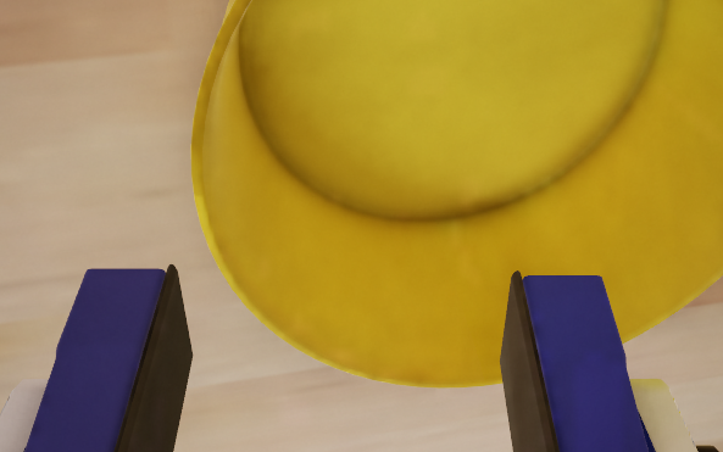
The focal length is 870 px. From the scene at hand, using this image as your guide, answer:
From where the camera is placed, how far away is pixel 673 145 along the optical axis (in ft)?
0.651

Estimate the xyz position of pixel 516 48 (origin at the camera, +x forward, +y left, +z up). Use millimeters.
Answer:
(196, -35, 40)

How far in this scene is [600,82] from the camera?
0.206m

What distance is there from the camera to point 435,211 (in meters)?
0.219

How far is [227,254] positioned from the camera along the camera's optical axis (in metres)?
0.158

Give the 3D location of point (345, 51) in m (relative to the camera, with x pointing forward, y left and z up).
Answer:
(0.188, 0.003, 0.038)

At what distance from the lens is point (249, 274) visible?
0.165 metres

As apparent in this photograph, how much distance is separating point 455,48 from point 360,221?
48 millimetres

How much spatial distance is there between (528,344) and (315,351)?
2.97 inches

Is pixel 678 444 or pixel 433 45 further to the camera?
pixel 433 45

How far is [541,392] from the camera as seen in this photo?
100 millimetres

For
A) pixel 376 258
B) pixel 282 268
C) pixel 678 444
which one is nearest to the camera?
pixel 678 444

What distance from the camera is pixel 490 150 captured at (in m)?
0.211

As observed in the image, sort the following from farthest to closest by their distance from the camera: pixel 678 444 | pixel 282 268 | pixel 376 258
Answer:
pixel 376 258 > pixel 282 268 > pixel 678 444

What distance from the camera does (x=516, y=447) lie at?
0.113m

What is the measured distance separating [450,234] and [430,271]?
1.3 cm

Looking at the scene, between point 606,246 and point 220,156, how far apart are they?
96mm

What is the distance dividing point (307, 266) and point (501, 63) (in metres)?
0.063

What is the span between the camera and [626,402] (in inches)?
3.85

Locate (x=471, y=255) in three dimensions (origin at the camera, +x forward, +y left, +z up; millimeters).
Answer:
(214, -27, -7)

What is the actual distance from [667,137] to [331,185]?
3.11 inches

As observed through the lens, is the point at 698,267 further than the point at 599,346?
Yes

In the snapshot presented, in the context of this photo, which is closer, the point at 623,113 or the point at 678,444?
the point at 678,444
